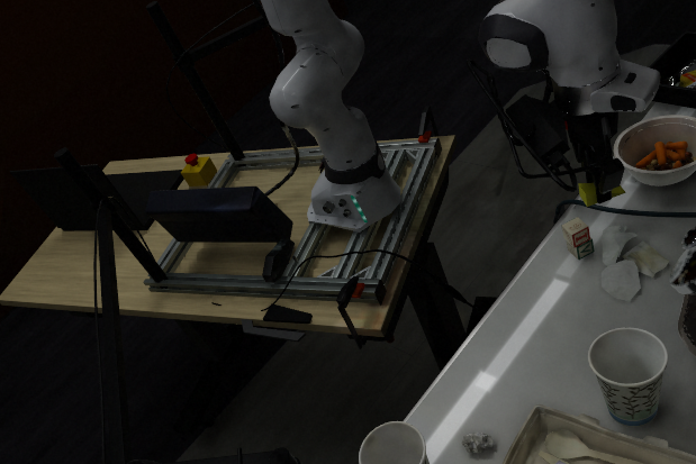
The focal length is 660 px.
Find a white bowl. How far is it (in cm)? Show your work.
Location: (683, 130)
Endpoints: (634, 176), (693, 116)
Size in pixels = sqrt((693 - 634)^2 + (176 - 116)^2) = 84 px
Actual size: about 14.7 cm
Depth = focal length * actual size / size in pixels = 660 * 14.7 / 84 = 115.5 cm
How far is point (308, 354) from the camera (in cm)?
237.0
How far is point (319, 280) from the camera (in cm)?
140.7
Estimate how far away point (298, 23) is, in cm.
113.5
